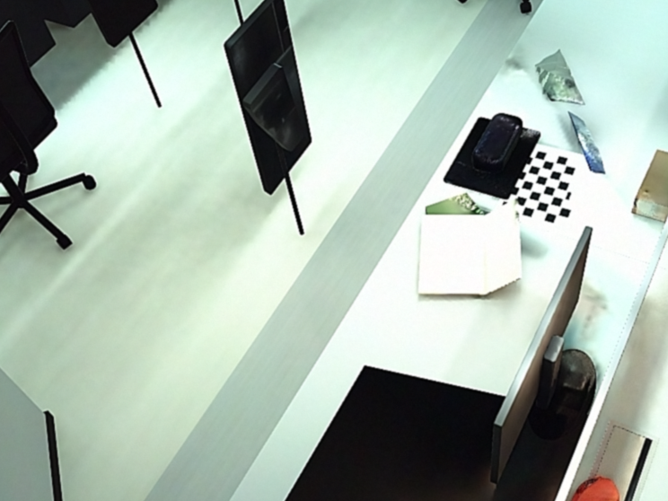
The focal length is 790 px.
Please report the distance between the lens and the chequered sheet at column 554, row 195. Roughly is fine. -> About 2.4 m.
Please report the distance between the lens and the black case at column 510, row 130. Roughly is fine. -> About 2.5 m.
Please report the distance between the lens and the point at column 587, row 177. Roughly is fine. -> About 2.4 m.
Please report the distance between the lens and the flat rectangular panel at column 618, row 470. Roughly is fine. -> About 1.8 m.
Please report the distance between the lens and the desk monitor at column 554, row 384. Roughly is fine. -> About 1.9 m.
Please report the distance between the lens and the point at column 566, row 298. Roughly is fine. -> About 1.8 m.
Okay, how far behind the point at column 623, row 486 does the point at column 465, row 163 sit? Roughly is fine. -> About 0.7 m.
